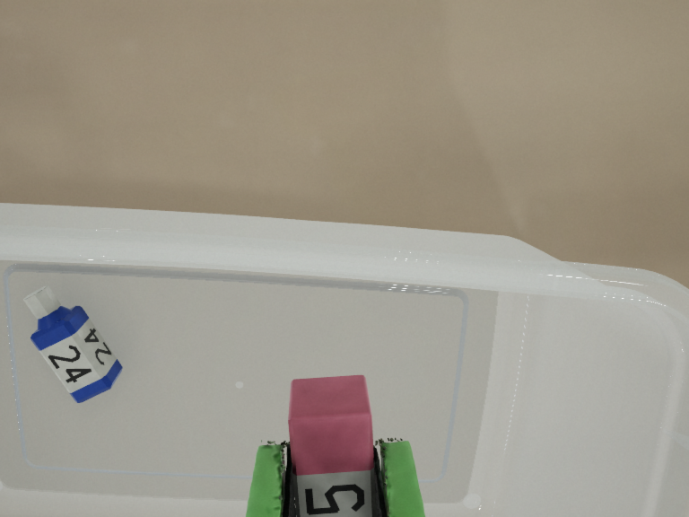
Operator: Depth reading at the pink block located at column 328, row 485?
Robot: 14.3 centimetres
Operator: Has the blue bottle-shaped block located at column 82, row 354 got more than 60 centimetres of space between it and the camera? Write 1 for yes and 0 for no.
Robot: 0
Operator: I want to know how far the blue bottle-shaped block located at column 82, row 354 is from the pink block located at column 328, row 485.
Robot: 17.6 centimetres
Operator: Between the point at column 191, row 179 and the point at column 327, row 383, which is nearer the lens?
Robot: the point at column 327, row 383
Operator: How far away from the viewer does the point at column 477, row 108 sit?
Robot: 27.5 centimetres
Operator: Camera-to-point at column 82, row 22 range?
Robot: 25.8 centimetres
